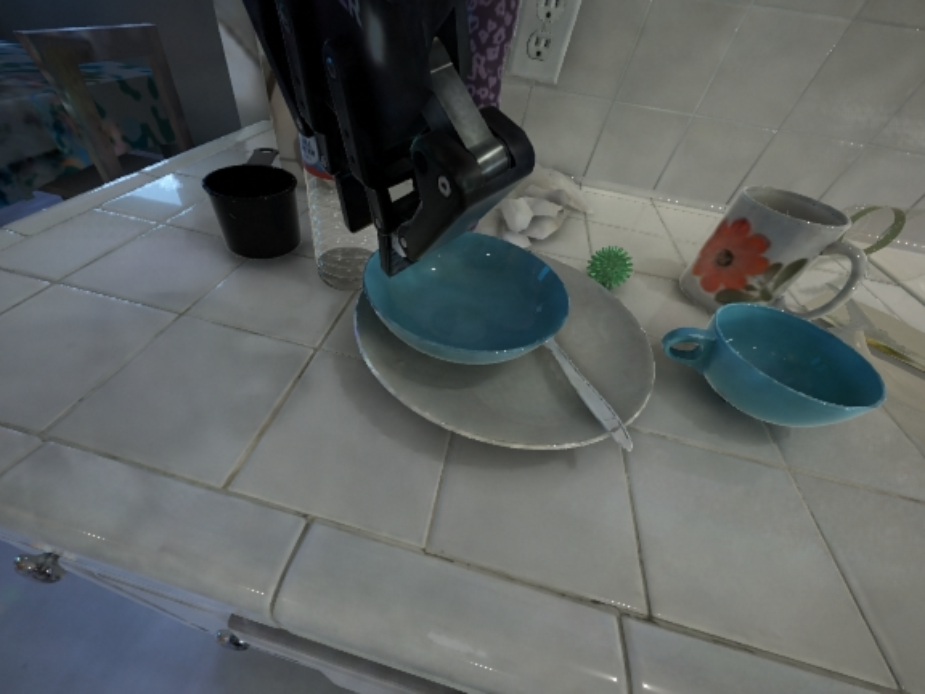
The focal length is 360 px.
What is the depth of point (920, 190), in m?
0.50
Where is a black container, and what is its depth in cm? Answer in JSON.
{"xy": [241, 211], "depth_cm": 30.4}
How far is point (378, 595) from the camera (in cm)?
16.6
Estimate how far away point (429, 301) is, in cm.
29.8
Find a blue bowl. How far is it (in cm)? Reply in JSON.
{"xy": [487, 309], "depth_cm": 29.9}
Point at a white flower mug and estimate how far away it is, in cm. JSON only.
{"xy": [760, 262], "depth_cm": 32.0}
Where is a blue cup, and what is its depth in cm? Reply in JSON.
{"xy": [733, 352], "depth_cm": 24.0}
